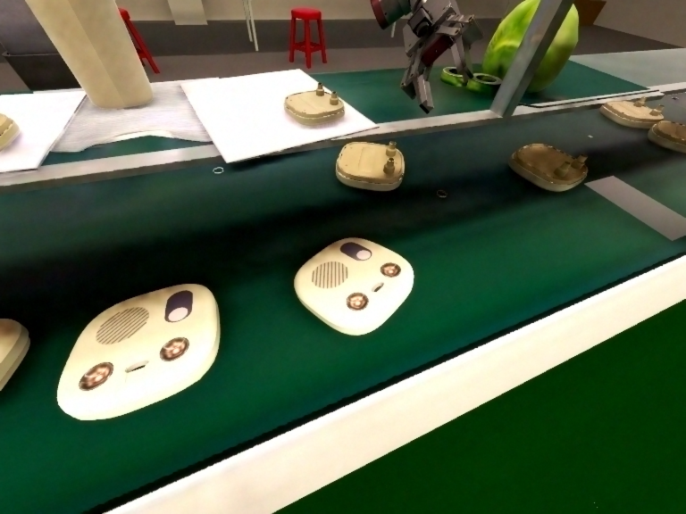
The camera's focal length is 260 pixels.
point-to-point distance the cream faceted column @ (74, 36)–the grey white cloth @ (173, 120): 15.8 centimetres
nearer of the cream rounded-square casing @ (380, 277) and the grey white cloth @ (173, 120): The cream rounded-square casing
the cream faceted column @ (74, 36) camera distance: 39.6 centimetres
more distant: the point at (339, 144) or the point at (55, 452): The point at (339, 144)
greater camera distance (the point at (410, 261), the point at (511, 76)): The point at (511, 76)
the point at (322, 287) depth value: 24.3 centimetres
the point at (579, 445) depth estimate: 19.9 centimetres
